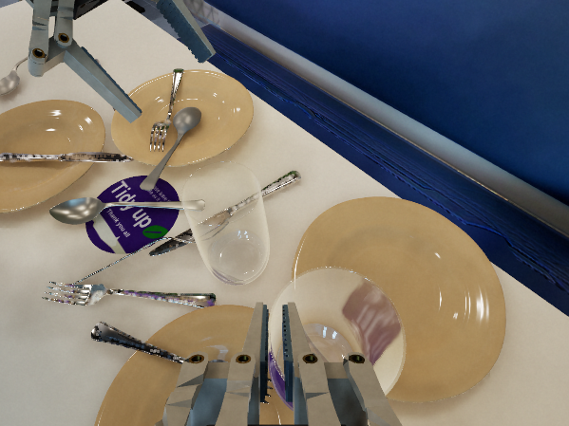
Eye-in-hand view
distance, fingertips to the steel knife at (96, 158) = 40.7 cm
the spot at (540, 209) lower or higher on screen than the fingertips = higher
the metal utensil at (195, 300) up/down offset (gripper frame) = 7.0 cm down
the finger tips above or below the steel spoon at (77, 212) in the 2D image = below
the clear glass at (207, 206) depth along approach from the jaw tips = 17.4 cm
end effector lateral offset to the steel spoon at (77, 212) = 26.7 cm to the left
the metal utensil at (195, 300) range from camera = 38.2 cm
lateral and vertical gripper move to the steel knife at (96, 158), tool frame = 25.5 cm to the left, then 8.8 cm up
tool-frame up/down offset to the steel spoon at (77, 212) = 1.6 cm up
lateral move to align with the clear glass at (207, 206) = 7.1 cm to the left
